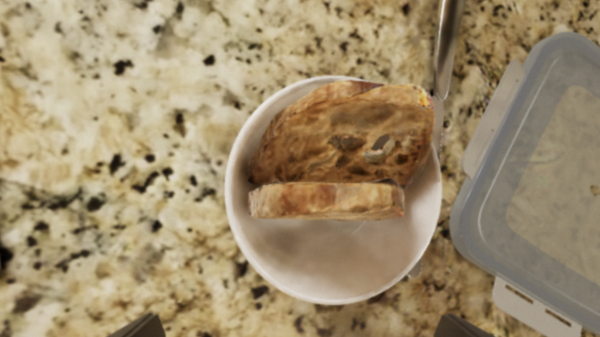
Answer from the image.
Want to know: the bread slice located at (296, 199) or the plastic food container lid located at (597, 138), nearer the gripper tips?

My pick is the bread slice.

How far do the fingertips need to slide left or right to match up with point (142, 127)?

Something like 8.4 cm to the left.

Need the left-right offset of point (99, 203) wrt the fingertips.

10.5 cm to the left, roughly.

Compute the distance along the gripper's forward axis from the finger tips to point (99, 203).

Approximately 10.4 cm.

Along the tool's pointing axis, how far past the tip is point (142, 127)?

Close to 13.4 cm.

